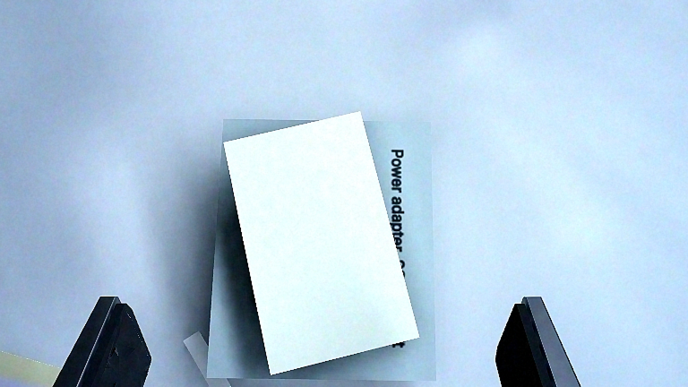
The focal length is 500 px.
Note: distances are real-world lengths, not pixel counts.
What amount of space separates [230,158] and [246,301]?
5.3 centimetres

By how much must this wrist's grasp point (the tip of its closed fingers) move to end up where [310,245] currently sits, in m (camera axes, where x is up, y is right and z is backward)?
(0.016, -0.006, -0.045)

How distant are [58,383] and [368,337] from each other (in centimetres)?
8.9

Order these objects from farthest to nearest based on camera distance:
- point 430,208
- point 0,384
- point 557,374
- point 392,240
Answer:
point 0,384, point 430,208, point 392,240, point 557,374

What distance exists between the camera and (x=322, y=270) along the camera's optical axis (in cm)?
16.4

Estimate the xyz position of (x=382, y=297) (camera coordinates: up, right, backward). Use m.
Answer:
(-0.034, 0.012, -0.162)

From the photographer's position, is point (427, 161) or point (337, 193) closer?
point (337, 193)

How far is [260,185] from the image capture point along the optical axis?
0.170 m

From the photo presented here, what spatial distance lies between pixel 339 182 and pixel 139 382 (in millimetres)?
85

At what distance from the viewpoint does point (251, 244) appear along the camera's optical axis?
0.166 m

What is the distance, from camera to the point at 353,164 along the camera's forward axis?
17.1 centimetres

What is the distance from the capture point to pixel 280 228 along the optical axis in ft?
0.547

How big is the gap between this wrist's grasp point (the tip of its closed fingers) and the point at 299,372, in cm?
6.7

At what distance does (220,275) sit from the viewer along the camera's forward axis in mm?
186

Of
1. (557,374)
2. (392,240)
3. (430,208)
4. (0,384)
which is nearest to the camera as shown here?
(557,374)

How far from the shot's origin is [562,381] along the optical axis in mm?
98

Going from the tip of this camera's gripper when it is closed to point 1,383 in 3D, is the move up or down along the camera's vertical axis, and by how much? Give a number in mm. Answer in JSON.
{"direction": "down", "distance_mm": 50}

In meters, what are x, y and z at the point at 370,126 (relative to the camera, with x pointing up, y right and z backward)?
(0.026, 0.010, -0.198)

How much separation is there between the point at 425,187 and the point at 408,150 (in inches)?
0.63

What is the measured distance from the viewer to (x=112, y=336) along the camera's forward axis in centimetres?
10.7

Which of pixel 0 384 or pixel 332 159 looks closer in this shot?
pixel 332 159

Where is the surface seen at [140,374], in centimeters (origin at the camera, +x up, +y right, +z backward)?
(-4.3, -4.9, -12.0)

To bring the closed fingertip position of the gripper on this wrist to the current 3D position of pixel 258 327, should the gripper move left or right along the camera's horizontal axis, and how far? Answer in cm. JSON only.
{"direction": "left", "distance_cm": 2.6}

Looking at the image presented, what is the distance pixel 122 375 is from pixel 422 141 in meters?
0.132

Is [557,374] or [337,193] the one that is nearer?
[557,374]

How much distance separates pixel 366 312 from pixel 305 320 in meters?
0.020

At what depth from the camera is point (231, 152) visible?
0.172 metres
